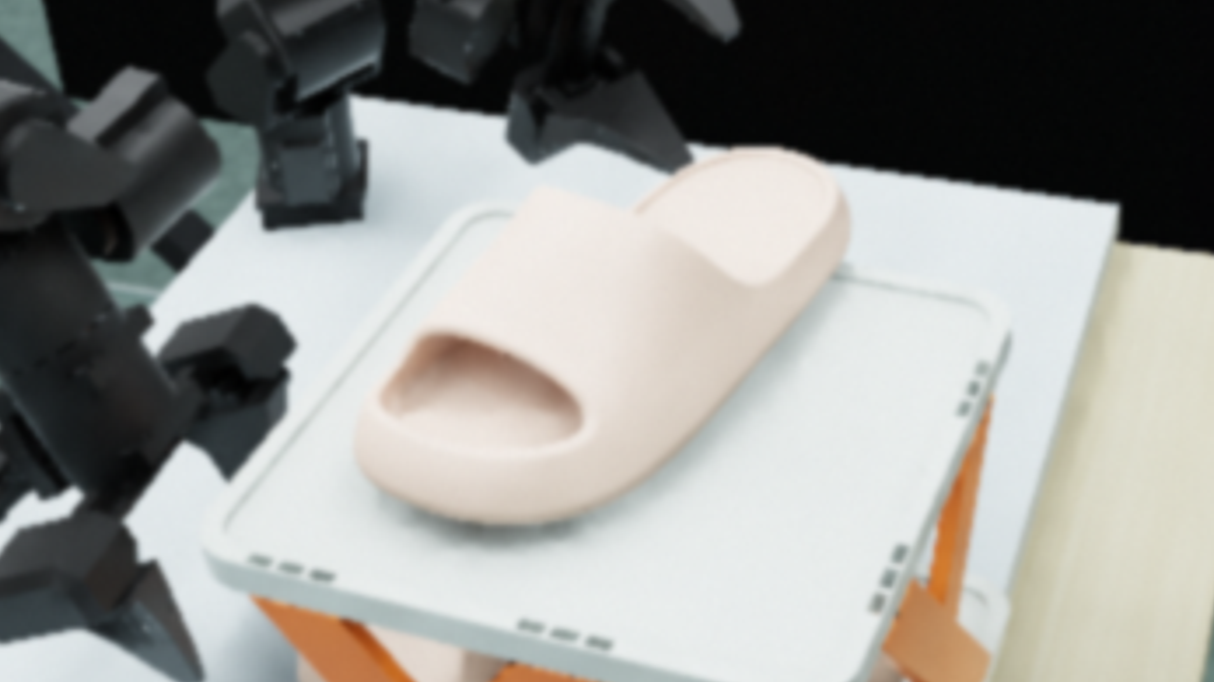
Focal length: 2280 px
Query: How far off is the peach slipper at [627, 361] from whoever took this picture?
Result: 857 millimeters
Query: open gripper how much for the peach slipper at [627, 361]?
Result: 109 millimeters
